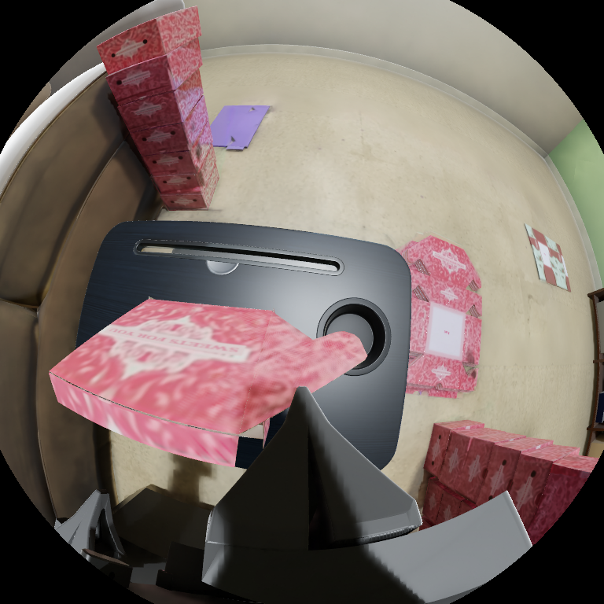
How far does the camera sit from the red box at pixel (183, 68), in millimetres?
=> About 226 mm.
For my depth test, please say which of the point at (96, 357) and the pink box blank at pixel (444, 292) is the farther object.
=> The pink box blank at pixel (444, 292).
Which object has the greater depth, the point at (359, 429) or the point at (266, 247)?
=> The point at (266, 247).
Give me the depth of the point at (97, 318). In millimetres, please.
=> About 283 mm.
Which has the larger depth value, the point at (156, 337) or the point at (410, 391)?
=> The point at (410, 391).
Straight-line distance, the red box at pixel (183, 68) to the pink box blank at pixel (444, 292), in millimetres?
=> About 818 mm.
